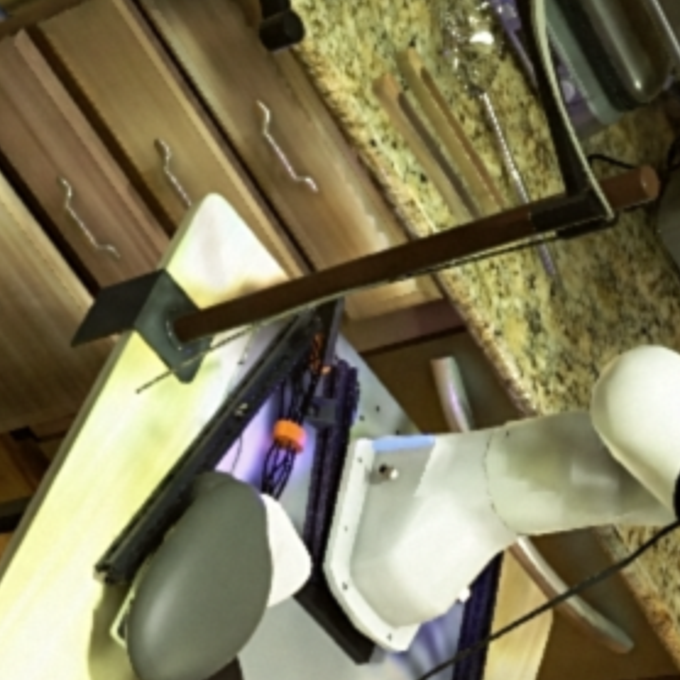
Q1. Quick one: how much further out is the drawer @ 135,113 than the dark grey oval gadget @ 192,646?
A: 2 ft
B: 1 ft
A1. A: 2 ft

Q2. What's the z-distance of pixel 642,671 from the camera?
A: 8 ft
B: 18 ft
C: 4 ft
A2. A: 8 ft

Q3. What's the distance from my viewpoint to pixel 380,245?
A: 7 ft
B: 15 ft
C: 10 ft
A3. A: 7 ft

Q4. For the log: distance between the dark grey oval gadget @ 192,646 and the drawer @ 135,113?
A: 9 ft
B: 3 ft
C: 1 ft
D: 5 ft
A4. B: 3 ft

